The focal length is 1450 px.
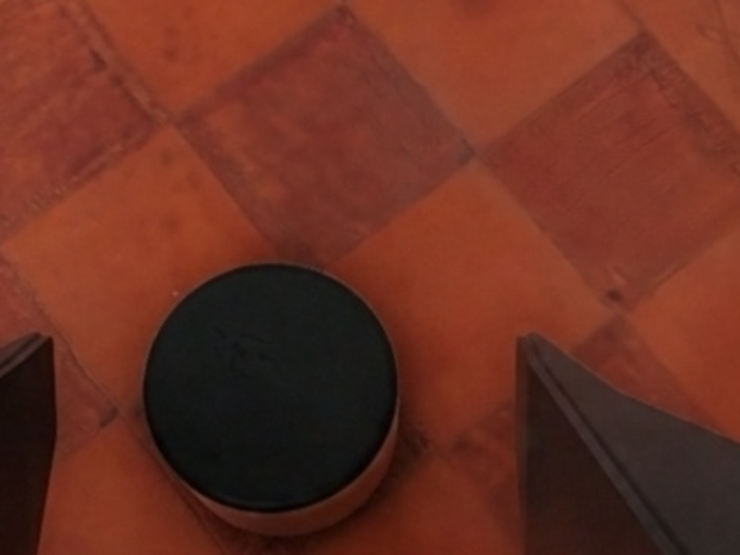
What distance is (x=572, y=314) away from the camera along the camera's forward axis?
19.1cm

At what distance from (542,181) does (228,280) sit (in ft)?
0.17

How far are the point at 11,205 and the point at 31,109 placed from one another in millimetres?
14

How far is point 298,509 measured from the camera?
0.16 m

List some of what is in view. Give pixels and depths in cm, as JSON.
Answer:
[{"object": "black cylinder", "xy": [292, 393], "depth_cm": 16.2}]

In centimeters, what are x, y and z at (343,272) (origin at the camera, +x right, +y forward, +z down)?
(-0.4, 19.4, -0.1)

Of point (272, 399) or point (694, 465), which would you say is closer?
point (694, 465)

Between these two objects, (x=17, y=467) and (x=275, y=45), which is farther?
(x=275, y=45)

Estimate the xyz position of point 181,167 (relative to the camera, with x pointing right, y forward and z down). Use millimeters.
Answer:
(-26, 198, -15)

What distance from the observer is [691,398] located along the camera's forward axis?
187mm

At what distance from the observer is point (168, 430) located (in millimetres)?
162

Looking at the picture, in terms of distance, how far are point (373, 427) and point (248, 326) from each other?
18 millimetres

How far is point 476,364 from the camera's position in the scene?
18.9cm

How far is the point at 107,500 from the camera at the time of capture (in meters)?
0.18

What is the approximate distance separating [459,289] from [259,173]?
1.24 inches

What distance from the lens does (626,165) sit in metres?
0.20

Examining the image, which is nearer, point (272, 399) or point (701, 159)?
point (272, 399)

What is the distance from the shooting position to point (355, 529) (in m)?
0.18
